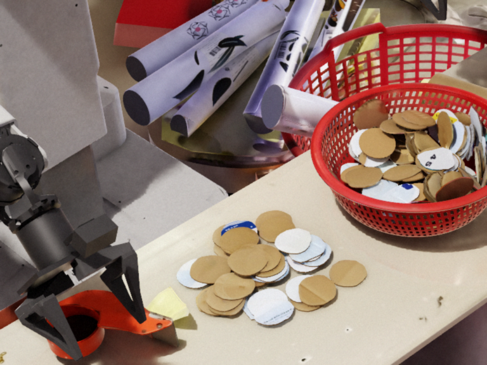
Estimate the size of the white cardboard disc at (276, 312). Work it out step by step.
Physical size ≈ 5.0 cm
Endpoints: (254, 312), (292, 312)
Apparent size = 292 - 254 = 38 px
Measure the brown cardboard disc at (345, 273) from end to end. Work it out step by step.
Physical size ≈ 5.2 cm
Endpoints: (329, 273), (367, 273)
Apparent size = 367 - 329 = 38 px
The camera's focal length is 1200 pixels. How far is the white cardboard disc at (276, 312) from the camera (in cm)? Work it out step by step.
Depth = focal length × physical size / apparent size = 1200 × 5.0 / 38 = 157.9 cm
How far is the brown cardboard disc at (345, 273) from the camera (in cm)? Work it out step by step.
Depth = focal length × physical size / apparent size = 1200 × 5.2 / 38 = 164.2 cm
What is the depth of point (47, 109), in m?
1.822
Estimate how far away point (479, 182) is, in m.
1.697
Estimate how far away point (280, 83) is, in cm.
236.3
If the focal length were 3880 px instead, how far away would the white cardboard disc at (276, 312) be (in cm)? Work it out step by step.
Depth = focal length × physical size / apparent size = 3880 × 5.0 / 38 = 510.5 cm
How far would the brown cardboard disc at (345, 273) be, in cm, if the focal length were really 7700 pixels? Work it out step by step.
Depth = focal length × physical size / apparent size = 7700 × 5.2 / 38 = 1053.7 cm
